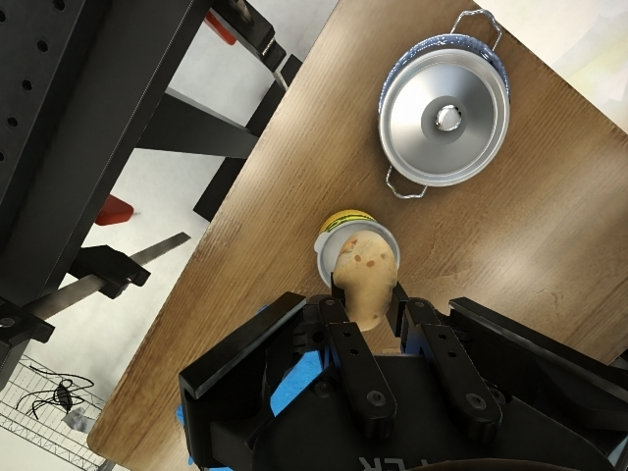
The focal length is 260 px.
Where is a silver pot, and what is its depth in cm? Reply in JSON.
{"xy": [430, 42], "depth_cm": 18.8}
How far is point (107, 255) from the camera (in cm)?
27.3
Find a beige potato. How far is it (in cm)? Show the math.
Location: (364, 269)
Edges: (350, 236), (383, 316)
Size in pixels = √((383 − 350)² + (316 − 236)²) = 87 px
True size ≈ 4.8 cm
Depth = focal length × true size / size in pixels = 260 × 4.8 / 87 = 14.3 cm
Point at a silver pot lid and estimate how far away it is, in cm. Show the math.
Location: (425, 136)
Edges: (444, 49), (444, 186)
Size in pixels = 186 − 49 = 137 px
True size ≈ 9.8 cm
Depth = focal length × true size / size in pixels = 260 × 9.8 / 137 = 18.6 cm
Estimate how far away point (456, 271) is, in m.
0.266
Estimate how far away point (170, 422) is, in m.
0.319
